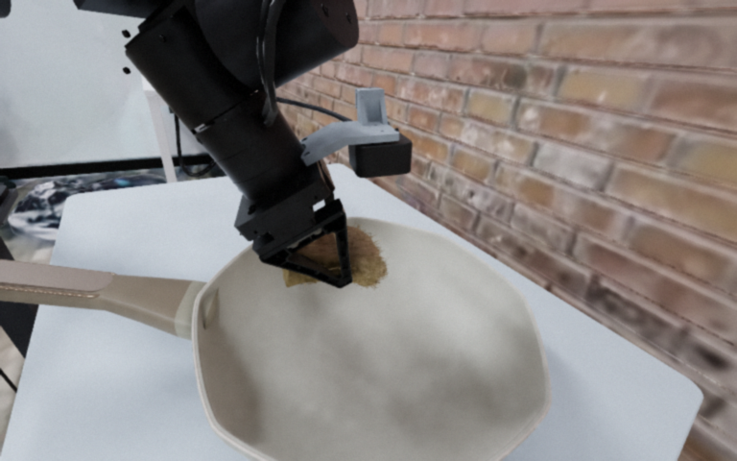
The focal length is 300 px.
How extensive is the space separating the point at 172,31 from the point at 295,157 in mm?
90

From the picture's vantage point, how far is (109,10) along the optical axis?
0.162m

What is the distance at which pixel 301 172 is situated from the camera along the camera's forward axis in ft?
0.701

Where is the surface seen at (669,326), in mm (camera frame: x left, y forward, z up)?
(-433, 436, -137)

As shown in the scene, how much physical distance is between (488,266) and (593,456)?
188 millimetres

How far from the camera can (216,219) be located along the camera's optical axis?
1.789 ft

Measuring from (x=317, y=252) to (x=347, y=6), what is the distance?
17.6 centimetres

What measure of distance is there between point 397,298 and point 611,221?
1.184 ft

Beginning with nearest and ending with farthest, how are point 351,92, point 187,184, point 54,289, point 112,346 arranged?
1. point 54,289
2. point 112,346
3. point 187,184
4. point 351,92

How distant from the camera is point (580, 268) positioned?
52.4 centimetres

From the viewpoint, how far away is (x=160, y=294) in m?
0.256

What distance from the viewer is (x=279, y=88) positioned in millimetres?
1581

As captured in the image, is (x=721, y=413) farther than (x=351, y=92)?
No

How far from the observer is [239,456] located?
0.241 meters

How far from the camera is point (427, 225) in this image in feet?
1.996

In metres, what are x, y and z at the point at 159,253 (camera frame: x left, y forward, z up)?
(0.308, 0.448, -0.033)

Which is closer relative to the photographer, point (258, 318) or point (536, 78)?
point (258, 318)

